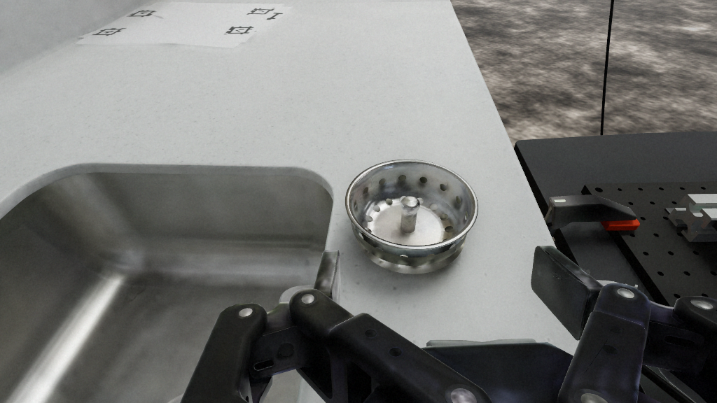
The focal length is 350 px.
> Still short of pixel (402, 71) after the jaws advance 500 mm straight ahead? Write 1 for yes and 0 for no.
0
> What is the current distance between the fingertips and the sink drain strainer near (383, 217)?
79 mm.
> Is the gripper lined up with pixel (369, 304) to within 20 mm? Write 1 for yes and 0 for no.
0
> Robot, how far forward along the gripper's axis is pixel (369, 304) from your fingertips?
20 mm.
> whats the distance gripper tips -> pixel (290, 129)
223 mm.
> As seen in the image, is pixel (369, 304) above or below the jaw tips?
Below.
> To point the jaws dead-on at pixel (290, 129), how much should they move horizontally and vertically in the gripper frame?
103 mm left / 39 mm up.
